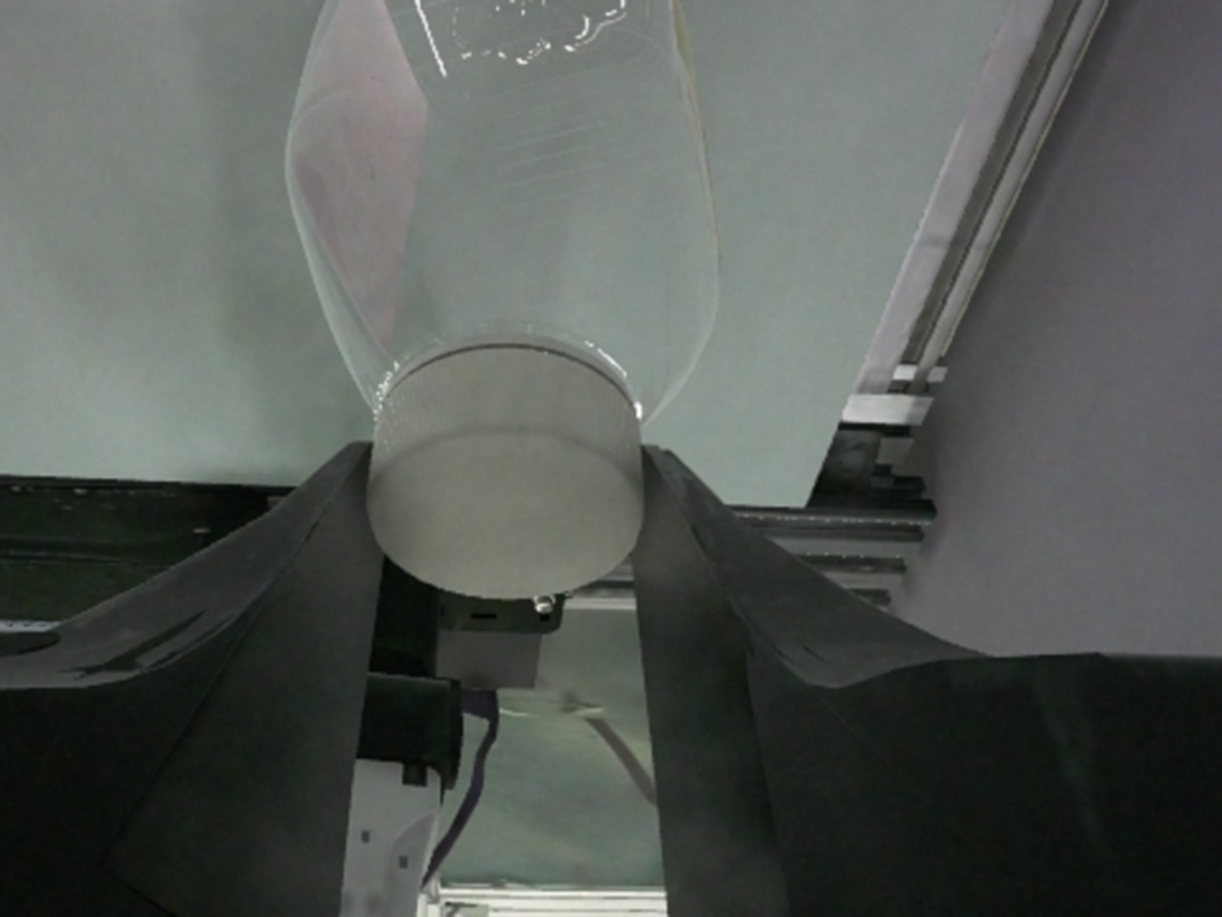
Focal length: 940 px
Question: What's the actual width across the white bottle cap at column 546, row 462 (inches)?
Answer: 1.5 in

Question: What's the length of the vector from the large clear bottle at column 546, row 220 to the white bottle cap at column 546, row 462 (inches)?
Answer: 1.6 in

Question: what depth is the large clear bottle at column 546, row 220 at
(Unit: inches)
Answer: 5.7 in

Question: Tell me how far into the scene the white bottle cap at column 546, row 462 sits, measured from the camera. (Unit: inches)
Answer: 5.2 in

